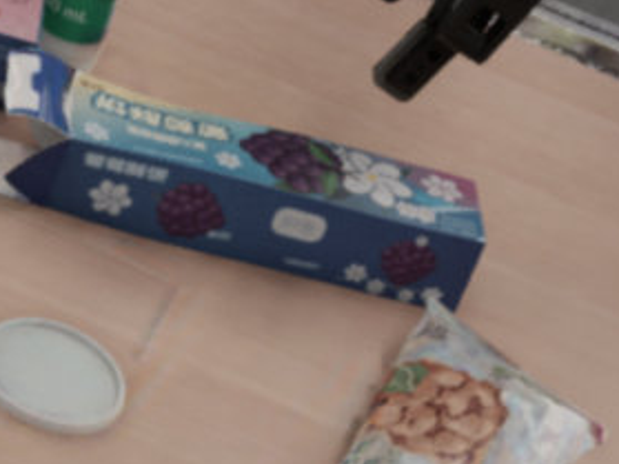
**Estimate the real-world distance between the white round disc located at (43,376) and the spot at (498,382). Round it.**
About 0.2m.

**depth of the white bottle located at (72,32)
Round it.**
About 1.5m.

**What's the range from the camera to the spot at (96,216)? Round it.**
About 1.4m.

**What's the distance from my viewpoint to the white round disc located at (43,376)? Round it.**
About 1.3m.

